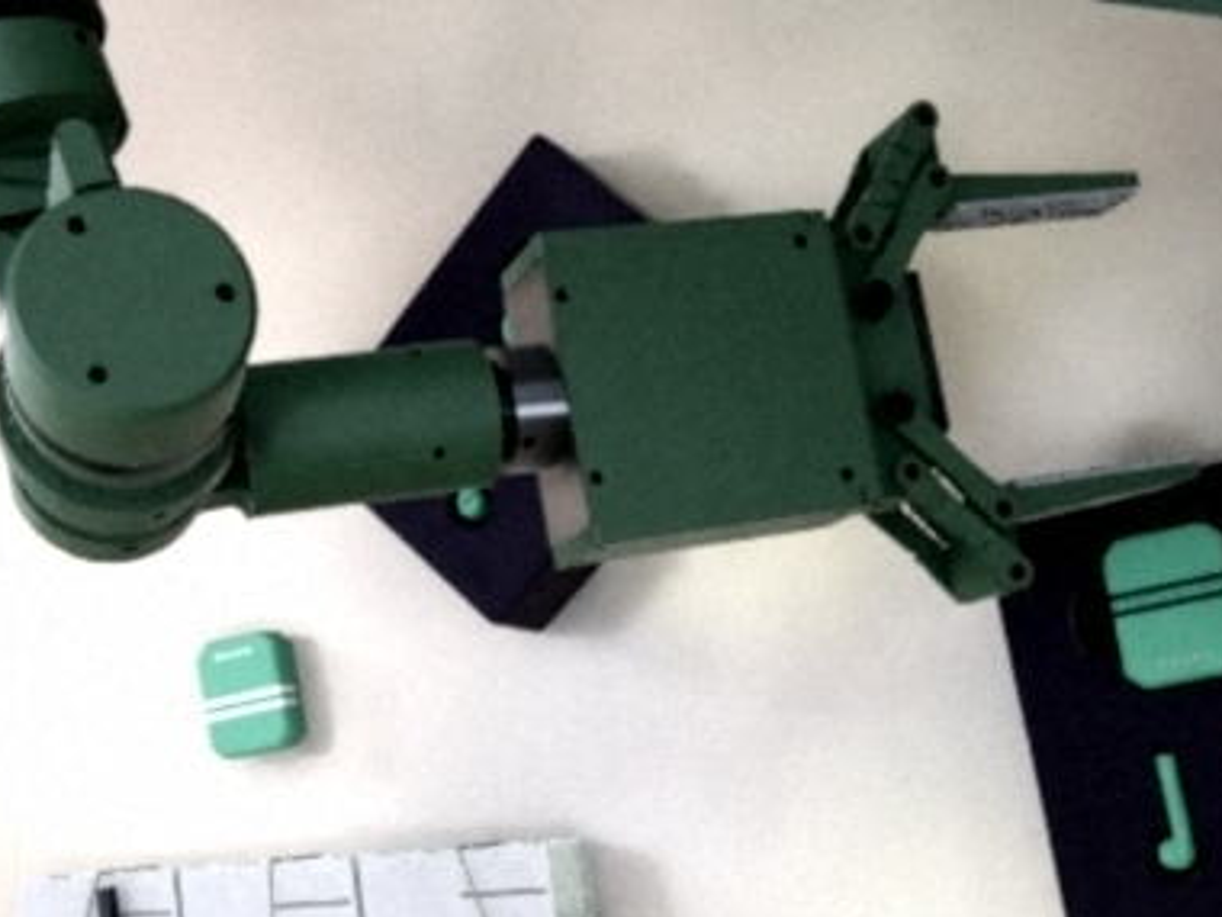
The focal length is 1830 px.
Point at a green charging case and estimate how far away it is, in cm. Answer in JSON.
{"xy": [233, 667], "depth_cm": 81.7}
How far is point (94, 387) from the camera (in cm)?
39.6
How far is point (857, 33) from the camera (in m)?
0.724
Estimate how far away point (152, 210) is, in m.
0.408
